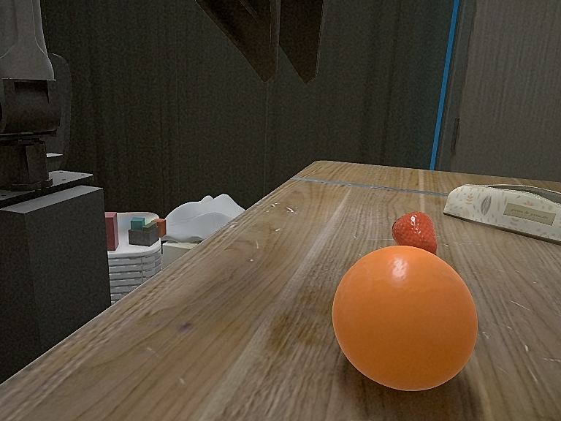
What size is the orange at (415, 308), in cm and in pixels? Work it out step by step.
Real size: about 7.0 cm
Edge pixels: (356, 368), (454, 270)
Apparent size = sqrt((454 - 356)^2 + (368 - 270)^2) = 139 px
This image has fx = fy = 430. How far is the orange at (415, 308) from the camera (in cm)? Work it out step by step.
Depth = focal length * real size / apparent size = 430 * 7.0 / 139 = 21.7 cm
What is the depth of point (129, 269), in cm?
110.5
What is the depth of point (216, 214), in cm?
155.2
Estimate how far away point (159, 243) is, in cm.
116.5
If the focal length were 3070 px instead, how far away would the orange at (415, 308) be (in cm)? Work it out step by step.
Depth = focal length * real size / apparent size = 3070 * 7.0 / 139 = 154.6 cm
